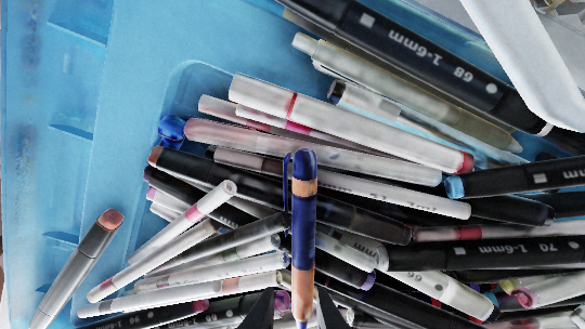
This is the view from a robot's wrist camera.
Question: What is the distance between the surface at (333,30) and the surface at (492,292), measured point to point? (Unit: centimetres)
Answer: It comes to 20.4 centimetres.

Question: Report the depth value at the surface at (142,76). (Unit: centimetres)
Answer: The surface at (142,76) sits about 16.3 centimetres away.

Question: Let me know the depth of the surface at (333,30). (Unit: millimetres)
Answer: The depth is 138 millimetres.

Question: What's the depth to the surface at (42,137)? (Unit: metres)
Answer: The camera is 0.184 metres from the surface at (42,137).

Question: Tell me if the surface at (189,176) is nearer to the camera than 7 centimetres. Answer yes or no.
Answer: no

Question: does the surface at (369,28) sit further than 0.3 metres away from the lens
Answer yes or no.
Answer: no

